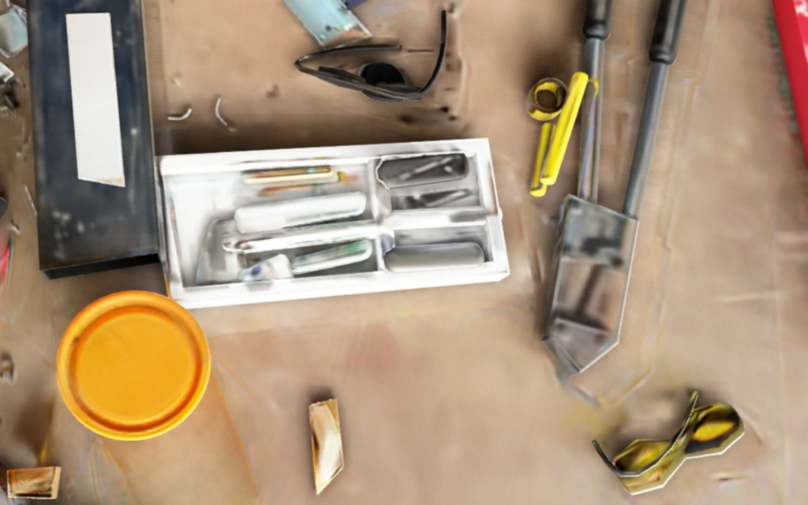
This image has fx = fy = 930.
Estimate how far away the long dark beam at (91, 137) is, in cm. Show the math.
True span ~ 10.8 cm
Edges: (32, 140), (153, 134)
Span in pixels = sqrt((153 - 32)**2 + (140 - 134)**2) = 121 px
Distance from the camera = focal length * true span / span in pixels = 930 * 10.8 / 121 = 83.0 cm
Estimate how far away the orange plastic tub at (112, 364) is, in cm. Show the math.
True span ~ 12.5 cm
Edges: (78, 419), (187, 310)
Span in pixels = sqrt((187 - 78)**2 + (419 - 310)**2) = 154 px
Distance from the camera = focal length * true span / span in pixels = 930 * 12.5 / 154 = 75.5 cm
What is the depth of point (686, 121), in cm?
104.7
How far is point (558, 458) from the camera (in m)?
0.933
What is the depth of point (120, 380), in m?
0.780
